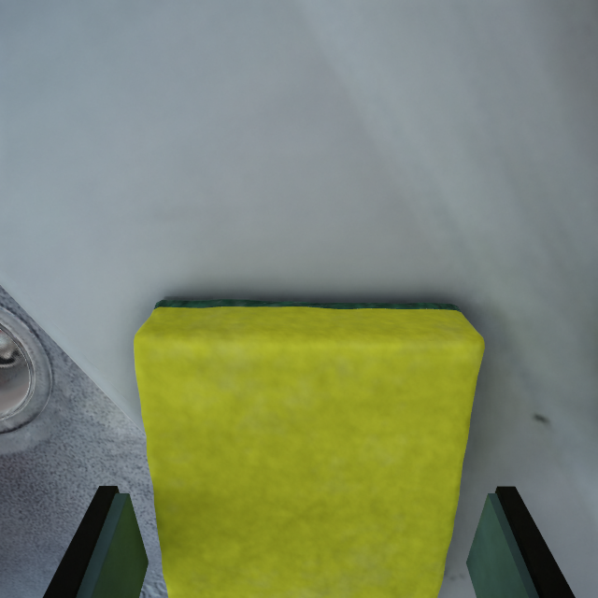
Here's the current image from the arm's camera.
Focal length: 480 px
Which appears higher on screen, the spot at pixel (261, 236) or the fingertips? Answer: The spot at pixel (261, 236) is higher in the picture.
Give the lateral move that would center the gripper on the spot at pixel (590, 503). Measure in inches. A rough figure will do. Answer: Just about 3 inches right.
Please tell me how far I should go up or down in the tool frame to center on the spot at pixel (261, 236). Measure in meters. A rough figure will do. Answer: It's 0.06 meters up in the gripper's frame.
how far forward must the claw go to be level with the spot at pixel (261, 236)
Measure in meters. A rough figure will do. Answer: 0.03 meters in the pointing direction.
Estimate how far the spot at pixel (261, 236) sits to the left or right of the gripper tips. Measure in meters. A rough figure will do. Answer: Just about 0.01 meters left.
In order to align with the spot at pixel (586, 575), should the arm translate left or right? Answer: That's right.
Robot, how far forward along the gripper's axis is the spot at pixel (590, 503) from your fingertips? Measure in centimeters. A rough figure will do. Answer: 2 centimeters or so.
